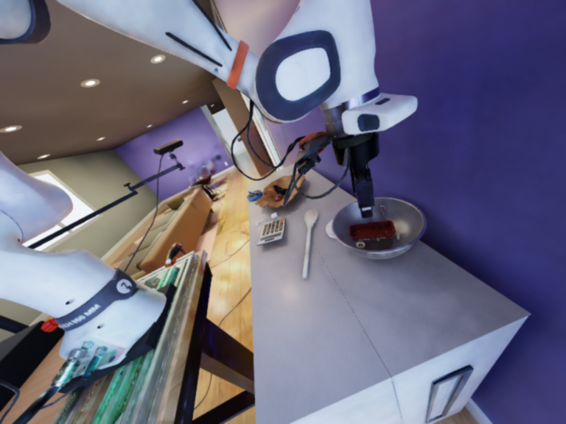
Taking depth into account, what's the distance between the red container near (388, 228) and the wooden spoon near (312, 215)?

269 millimeters

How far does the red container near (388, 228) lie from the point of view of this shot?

417 millimeters

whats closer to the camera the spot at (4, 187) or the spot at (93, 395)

the spot at (4, 187)

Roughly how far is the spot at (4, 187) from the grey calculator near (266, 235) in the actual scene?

543 millimeters

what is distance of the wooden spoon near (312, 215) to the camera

637 millimeters

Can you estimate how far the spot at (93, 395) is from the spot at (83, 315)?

219 millimeters

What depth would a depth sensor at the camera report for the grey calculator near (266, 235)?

626 millimeters

